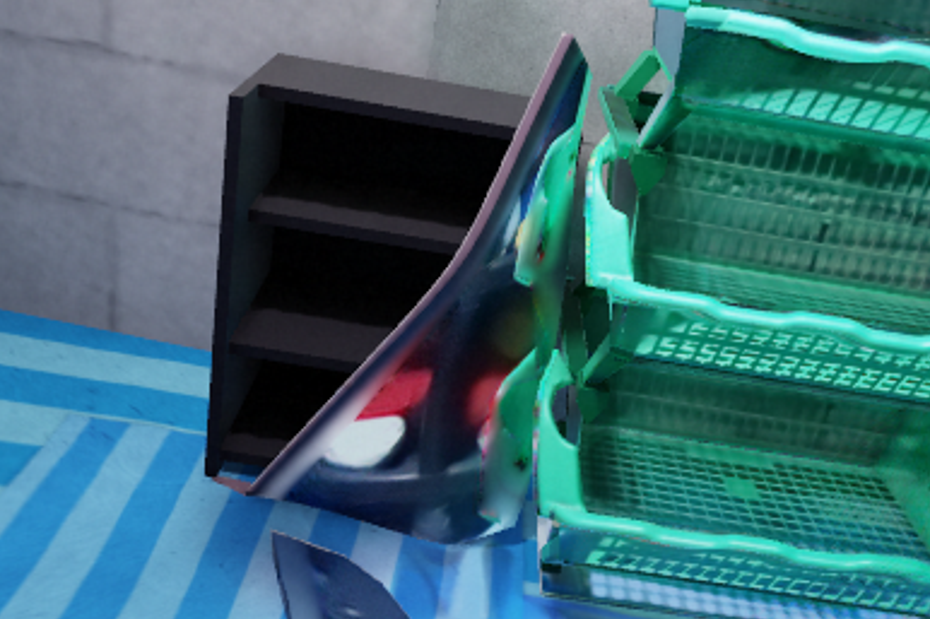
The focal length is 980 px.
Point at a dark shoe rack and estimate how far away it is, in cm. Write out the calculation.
Position in the image: (379, 316)
Opposite edges: (356, 519), (411, 77)
Apparent size = √((411 − 356)² + (519 − 77)²) = 445 px
Actual size ≈ 48.6 cm
Distance from the camera = focal length × actual size / apparent size = 980 × 48.6 / 445 = 107.0 cm
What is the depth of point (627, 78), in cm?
105.0
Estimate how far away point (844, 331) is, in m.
0.826
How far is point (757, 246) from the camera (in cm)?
116.7
